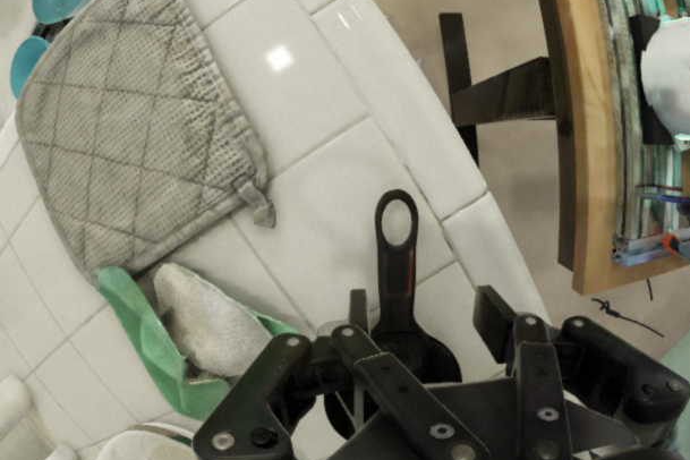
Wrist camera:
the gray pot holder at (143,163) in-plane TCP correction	17.2 cm to the left / 6.7 cm up.
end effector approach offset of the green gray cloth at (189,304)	4.7 cm.
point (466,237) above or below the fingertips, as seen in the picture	Above.
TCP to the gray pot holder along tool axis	5.7 cm.
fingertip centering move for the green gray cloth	14.3 cm to the left / 2.8 cm down.
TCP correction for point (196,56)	13.1 cm to the left / 13.4 cm up.
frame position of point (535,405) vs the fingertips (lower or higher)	Lower.
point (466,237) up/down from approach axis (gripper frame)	1.3 cm up.
